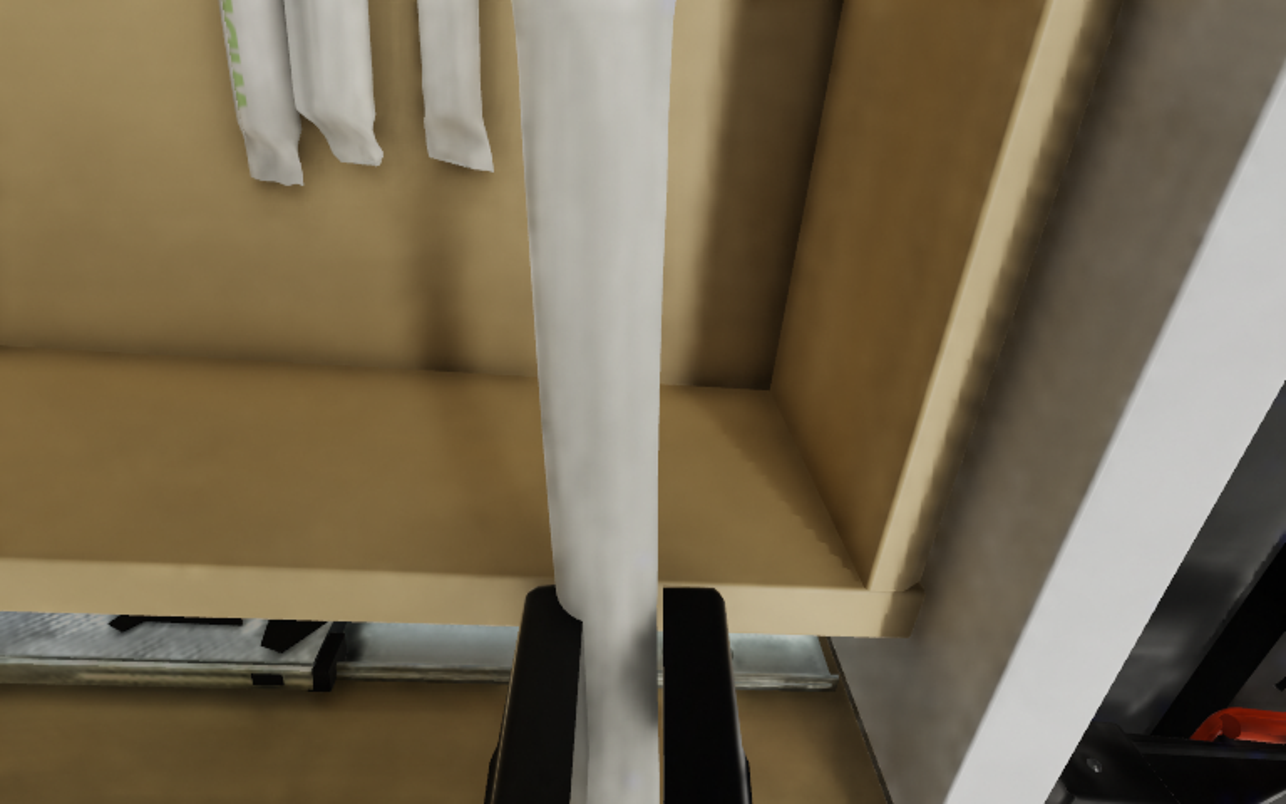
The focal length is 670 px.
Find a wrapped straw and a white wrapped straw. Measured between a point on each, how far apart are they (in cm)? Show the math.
Wrapped straw: at (601, 180), depth ≈ 5.1 cm
White wrapped straw: at (258, 82), depth ≈ 14.5 cm
Offset in the image plane ≈ 9.5 cm
Depth offset = 14.5 - 5.1 = 9.4 cm
Distance = √(offset in the image plane² + depth offset²) = √(9.5² + 9.4²) = 13.4 cm
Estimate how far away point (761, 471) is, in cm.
15.8
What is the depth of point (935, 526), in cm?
12.1
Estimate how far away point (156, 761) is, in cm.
16.6
